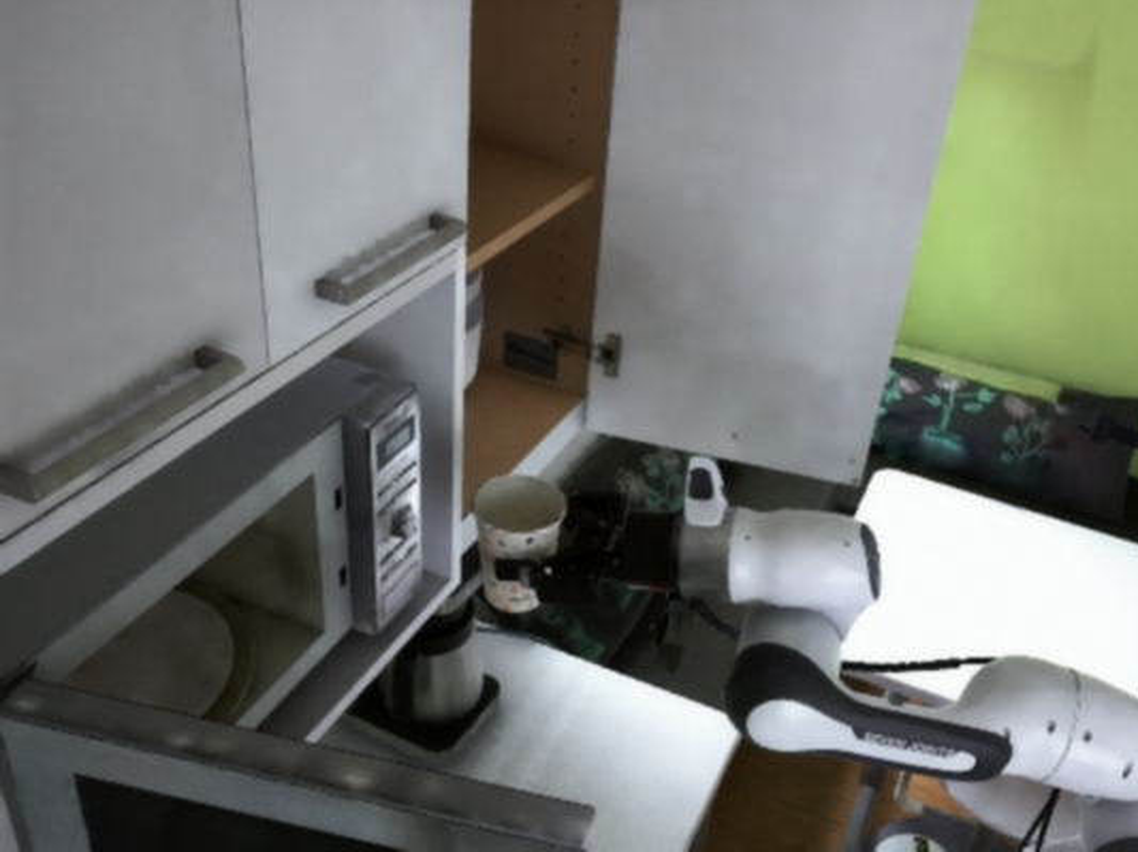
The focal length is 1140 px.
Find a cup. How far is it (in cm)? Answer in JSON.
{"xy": [522, 515], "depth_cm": 112.4}
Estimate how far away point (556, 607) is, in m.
2.31
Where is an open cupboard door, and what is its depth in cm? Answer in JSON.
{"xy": [786, 285], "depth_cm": 143.8}
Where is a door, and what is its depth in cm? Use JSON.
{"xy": [370, 139], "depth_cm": 88.9}
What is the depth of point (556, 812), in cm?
70.5
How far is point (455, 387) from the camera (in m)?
1.15
